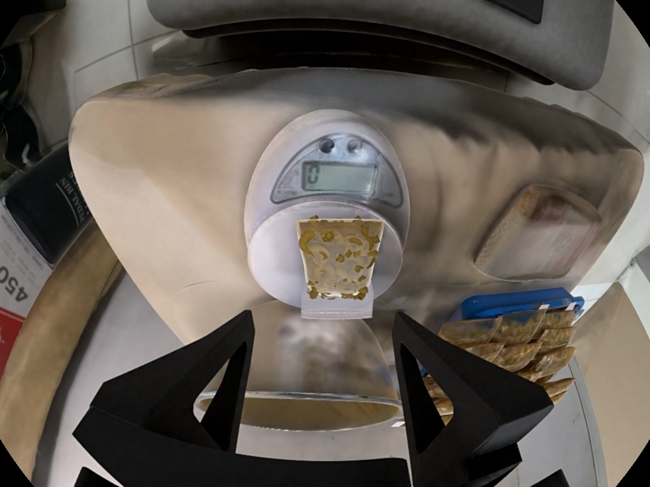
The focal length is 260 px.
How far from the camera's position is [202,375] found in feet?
0.203

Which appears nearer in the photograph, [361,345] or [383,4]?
[383,4]

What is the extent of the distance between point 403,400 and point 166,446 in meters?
0.091

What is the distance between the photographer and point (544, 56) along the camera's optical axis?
0.436 ft

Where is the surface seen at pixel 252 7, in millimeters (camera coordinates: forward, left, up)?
(137, 55, 180)

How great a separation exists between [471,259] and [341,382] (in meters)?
0.159

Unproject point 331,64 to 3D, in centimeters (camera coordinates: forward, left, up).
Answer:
(30.6, -0.8, 24.9)

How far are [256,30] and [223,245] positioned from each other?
23.5 cm

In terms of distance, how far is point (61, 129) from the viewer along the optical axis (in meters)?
0.316

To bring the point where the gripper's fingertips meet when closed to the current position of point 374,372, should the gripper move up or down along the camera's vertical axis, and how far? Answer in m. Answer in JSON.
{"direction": "down", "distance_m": 0.067}

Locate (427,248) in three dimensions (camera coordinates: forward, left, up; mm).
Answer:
(210, -87, -5)

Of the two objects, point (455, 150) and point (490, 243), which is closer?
point (455, 150)

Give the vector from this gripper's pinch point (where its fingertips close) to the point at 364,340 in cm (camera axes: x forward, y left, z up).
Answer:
(9.8, -3.4, -4.8)

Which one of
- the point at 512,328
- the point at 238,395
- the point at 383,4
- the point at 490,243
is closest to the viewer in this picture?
the point at 238,395

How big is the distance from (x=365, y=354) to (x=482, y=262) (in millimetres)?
124

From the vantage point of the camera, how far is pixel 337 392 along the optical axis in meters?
0.158

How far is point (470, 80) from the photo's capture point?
0.303 metres

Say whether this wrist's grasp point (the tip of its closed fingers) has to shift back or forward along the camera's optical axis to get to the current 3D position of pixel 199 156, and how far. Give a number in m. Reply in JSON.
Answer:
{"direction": "forward", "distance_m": 0.038}

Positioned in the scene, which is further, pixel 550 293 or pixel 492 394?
pixel 550 293

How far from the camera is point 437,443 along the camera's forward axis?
5.9cm

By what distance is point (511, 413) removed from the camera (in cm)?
3.7

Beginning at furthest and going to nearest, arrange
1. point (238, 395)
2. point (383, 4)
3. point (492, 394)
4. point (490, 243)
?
point (490, 243) > point (383, 4) > point (238, 395) > point (492, 394)

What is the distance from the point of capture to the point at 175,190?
0.171 m

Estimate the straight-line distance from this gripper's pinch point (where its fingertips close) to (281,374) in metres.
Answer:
0.079

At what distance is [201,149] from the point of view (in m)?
0.150

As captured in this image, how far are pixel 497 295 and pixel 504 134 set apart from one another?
18.7 cm

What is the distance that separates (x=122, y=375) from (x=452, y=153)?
0.639 feet
